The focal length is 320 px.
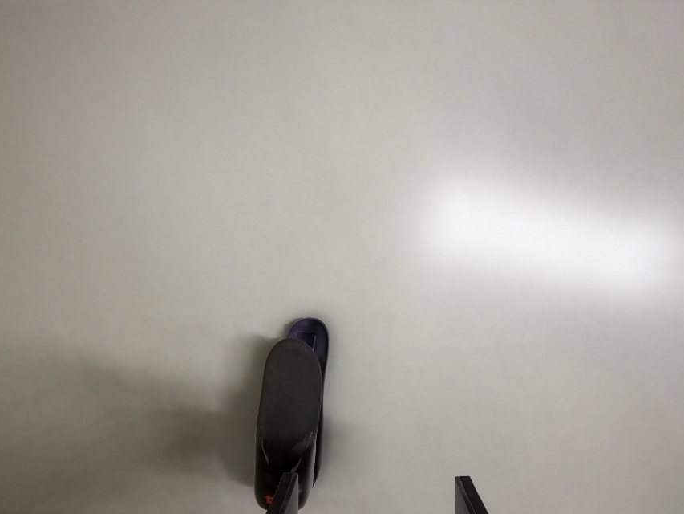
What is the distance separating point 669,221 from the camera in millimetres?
254

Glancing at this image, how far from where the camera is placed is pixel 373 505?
26.1cm

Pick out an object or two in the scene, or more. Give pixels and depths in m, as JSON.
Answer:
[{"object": "black stapler", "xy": [290, 376], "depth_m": 0.213}]

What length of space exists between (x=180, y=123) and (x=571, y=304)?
1.195 ft

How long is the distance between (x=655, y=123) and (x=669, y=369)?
210mm

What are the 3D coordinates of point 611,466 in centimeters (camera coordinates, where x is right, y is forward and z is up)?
(22.3, 24.8, -17.2)

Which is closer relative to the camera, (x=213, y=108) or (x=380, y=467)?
(x=380, y=467)

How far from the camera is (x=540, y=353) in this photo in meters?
0.26

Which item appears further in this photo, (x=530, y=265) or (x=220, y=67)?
(x=220, y=67)

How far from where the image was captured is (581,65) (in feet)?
0.87

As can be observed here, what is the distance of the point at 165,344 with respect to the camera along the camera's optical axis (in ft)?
0.92

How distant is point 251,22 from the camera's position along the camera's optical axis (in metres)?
0.29

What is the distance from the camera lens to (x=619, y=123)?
26.1 cm

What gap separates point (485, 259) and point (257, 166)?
20.8 centimetres

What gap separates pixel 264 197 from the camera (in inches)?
11.01

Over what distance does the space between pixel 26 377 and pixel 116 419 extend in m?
0.08

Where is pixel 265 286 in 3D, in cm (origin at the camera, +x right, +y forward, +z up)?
(-6.2, 27.6, -2.4)
